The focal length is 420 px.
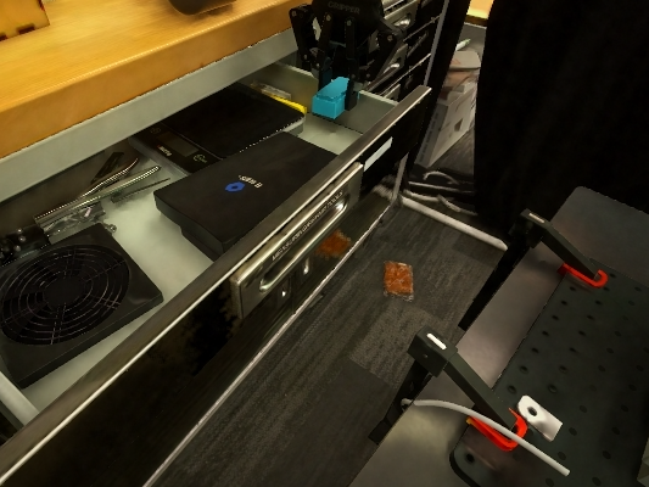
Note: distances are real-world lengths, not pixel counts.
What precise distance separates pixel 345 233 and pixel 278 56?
666 millimetres

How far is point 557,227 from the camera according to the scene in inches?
21.33

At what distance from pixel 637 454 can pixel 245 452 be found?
90.4cm

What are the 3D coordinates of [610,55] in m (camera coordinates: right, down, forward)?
(0.752, -0.497, 1.145)

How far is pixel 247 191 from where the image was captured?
1.428 ft

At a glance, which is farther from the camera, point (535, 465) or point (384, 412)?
point (384, 412)

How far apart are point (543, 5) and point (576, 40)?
132 mm

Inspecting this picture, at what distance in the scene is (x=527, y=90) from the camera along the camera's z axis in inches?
52.35

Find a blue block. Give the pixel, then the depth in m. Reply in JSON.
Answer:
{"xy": [323, 106], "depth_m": 0.500}

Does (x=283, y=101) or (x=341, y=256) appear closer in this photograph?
(x=283, y=101)

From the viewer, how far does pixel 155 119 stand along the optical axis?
0.43 meters

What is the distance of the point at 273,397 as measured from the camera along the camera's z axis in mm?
1143

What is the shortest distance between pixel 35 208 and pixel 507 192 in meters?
1.51

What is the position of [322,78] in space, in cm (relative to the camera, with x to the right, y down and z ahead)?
(-0.4, -20.1, 50.6)

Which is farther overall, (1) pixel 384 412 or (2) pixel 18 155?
(1) pixel 384 412

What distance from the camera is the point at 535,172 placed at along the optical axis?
1453mm

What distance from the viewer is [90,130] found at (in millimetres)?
375

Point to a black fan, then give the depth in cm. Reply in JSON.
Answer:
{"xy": [26, 319], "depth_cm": 33.6}

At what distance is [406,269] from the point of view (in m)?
1.49
